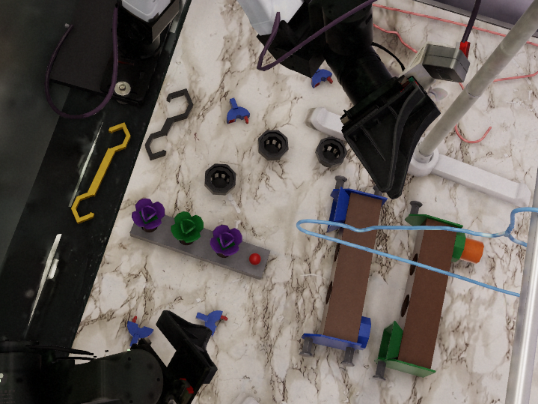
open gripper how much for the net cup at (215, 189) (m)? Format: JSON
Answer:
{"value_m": 0.046}
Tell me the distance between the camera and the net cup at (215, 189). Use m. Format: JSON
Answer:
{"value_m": 1.190}
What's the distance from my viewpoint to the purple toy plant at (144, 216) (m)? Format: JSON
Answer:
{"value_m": 1.119}
